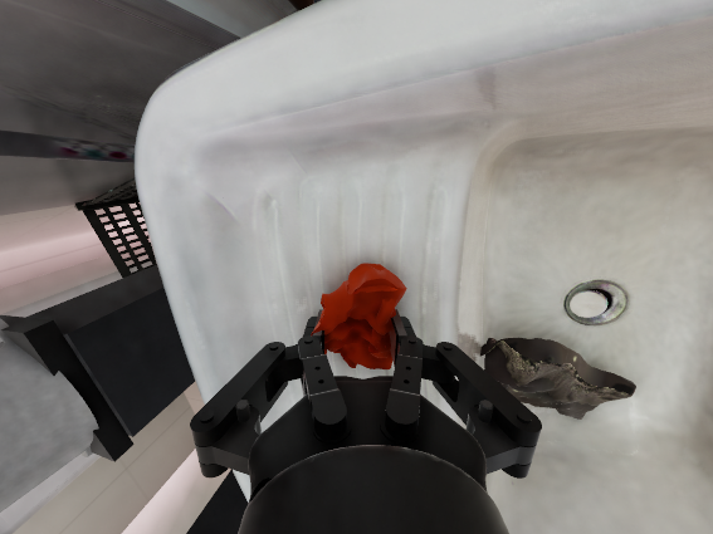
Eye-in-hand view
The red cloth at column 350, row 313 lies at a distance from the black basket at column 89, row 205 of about 93.2 cm.
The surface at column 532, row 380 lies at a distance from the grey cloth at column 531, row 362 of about 2.9 cm.
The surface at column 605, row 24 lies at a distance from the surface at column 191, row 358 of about 24.4 cm.
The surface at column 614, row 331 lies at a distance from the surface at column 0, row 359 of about 67.4 cm.
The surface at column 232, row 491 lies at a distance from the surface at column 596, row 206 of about 79.1 cm.
